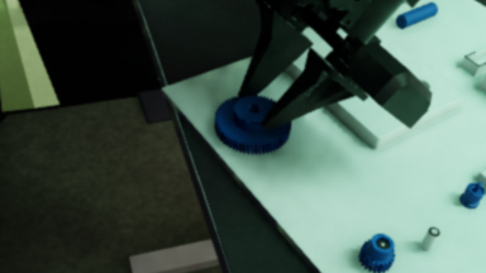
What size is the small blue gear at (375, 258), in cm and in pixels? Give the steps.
Physical span ≈ 2.7 cm
Endpoints: (369, 271), (387, 235)
Span in the image = √((387 − 369)² + (271 − 235)²) = 40 px
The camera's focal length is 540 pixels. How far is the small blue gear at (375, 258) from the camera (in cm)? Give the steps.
Distance = focal length × physical span / span in the image = 540 × 2.7 / 40 = 36.5 cm
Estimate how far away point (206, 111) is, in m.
0.453
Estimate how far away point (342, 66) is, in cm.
37.2
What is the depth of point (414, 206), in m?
0.403
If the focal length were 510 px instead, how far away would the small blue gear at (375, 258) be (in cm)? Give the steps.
Distance = focal length × physical span / span in the image = 510 × 2.7 / 40 = 34.4 cm
